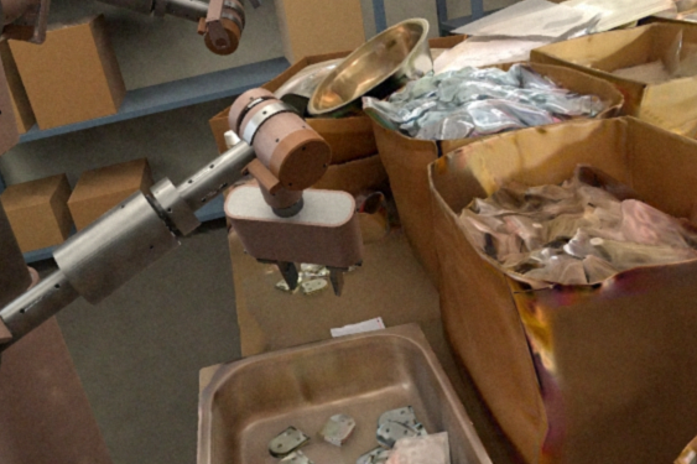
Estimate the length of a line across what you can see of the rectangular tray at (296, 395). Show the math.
Physical size ≈ 27.9 cm
Edge pixels: (199, 398), (459, 398)
Apparent size = 459 - 199 = 260 px
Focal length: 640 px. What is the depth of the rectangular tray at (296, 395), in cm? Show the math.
Depth = focal length × physical size / apparent size = 640 × 27.9 / 260 = 68.7 cm
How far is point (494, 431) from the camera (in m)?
0.632
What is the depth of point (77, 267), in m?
0.517
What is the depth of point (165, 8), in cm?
115.6
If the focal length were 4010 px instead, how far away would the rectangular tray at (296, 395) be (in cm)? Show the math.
Depth = focal length × physical size / apparent size = 4010 × 27.9 / 260 = 430.3 cm
